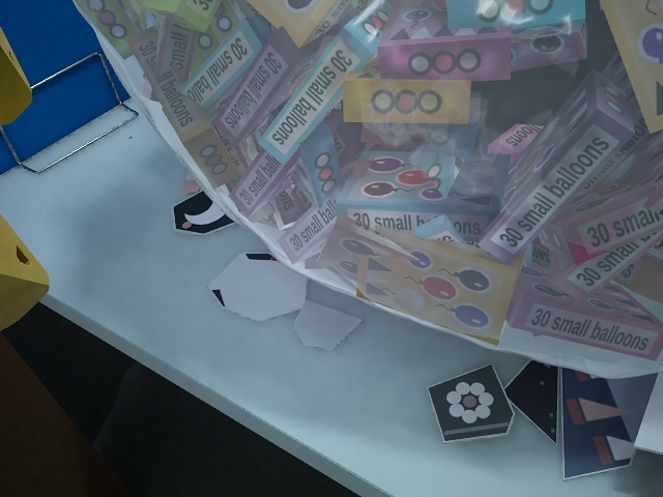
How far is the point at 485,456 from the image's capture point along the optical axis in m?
0.41

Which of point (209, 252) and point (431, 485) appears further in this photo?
point (209, 252)

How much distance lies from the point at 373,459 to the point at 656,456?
0.567ft

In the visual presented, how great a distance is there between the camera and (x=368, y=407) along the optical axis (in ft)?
1.48

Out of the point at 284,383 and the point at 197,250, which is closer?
the point at 284,383

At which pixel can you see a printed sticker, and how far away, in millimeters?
(458,407), 436 millimeters

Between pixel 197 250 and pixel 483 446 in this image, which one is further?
pixel 197 250

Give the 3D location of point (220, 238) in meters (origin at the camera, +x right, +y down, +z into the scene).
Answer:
(-0.104, -0.009, 0.607)

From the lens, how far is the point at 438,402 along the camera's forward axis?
0.44 metres

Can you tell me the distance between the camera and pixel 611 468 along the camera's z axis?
391mm

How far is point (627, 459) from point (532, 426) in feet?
0.19

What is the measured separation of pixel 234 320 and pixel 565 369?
0.836 feet

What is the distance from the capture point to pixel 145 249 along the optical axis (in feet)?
2.01

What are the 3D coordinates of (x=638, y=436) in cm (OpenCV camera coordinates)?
(17.2, 10.6, 36.5)

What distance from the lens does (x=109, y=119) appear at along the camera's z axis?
0.81 m

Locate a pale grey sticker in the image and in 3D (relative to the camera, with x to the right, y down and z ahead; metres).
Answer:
(313,320), at (-0.014, 0.057, 0.512)

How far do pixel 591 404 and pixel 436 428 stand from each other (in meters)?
0.10

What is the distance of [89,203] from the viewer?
68.2 centimetres

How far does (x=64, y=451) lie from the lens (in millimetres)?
689
